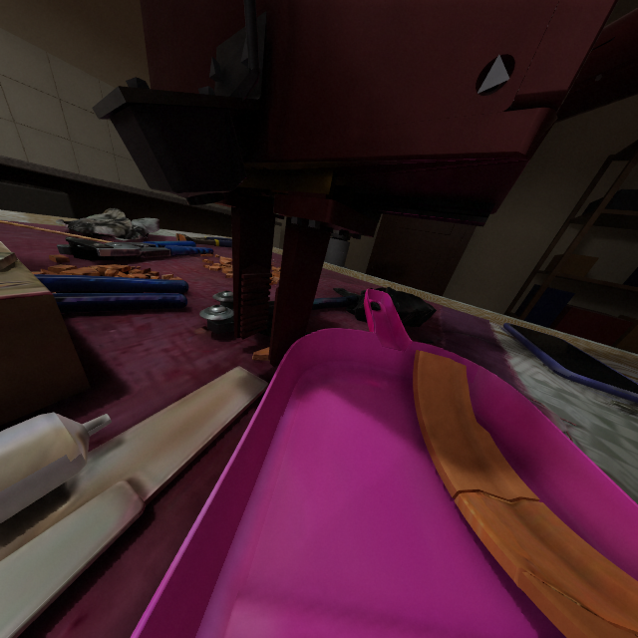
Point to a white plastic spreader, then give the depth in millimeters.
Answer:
(120, 504), 50 millimeters

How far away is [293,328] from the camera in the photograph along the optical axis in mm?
100

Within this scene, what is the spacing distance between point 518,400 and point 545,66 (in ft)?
0.418

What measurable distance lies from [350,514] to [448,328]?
267mm

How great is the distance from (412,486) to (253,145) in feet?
0.443

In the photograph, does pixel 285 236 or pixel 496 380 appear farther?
pixel 496 380

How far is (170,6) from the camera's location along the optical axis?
7.1 centimetres

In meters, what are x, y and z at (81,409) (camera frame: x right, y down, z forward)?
(-0.096, 0.036, 0.075)

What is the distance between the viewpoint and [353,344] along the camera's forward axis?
12.5 centimetres

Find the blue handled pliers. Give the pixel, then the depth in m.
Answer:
[157,298], 0.146 m

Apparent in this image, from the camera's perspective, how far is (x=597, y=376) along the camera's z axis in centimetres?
18.4

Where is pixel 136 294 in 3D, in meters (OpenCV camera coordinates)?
(-0.139, -0.019, 0.140)

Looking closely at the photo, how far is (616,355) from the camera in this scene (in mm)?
304

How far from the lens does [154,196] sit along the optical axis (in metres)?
1.228

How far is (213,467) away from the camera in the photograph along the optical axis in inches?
2.60

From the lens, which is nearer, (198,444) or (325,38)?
(325,38)

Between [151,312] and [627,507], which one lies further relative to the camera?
[151,312]

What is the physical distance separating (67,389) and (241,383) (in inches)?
2.58

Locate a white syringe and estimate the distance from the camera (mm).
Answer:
[48, 451], 46 mm

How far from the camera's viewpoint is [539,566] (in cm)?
5.0
